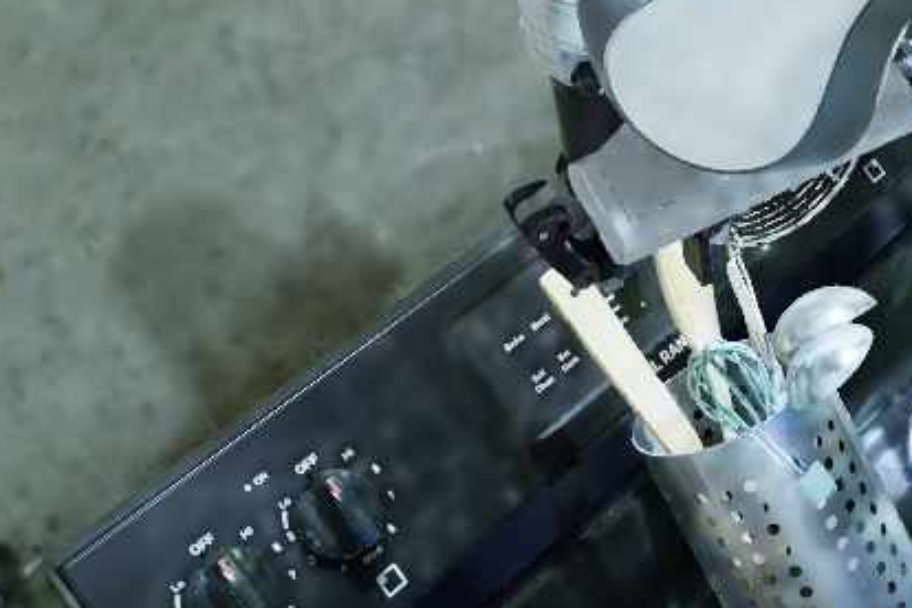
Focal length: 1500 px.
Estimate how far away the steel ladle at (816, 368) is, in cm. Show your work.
Physical size ≈ 5.4 cm
Opposite edges: (788, 397), (859, 326)
Size in pixels = √((859 − 788)² + (397 − 326)²) = 100 px
Distance from the camera = focal length × physical size ÷ size in pixels = 1500 × 5.4 ÷ 100 = 81.0 cm
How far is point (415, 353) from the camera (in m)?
0.921
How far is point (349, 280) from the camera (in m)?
1.018
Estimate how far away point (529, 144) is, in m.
1.107
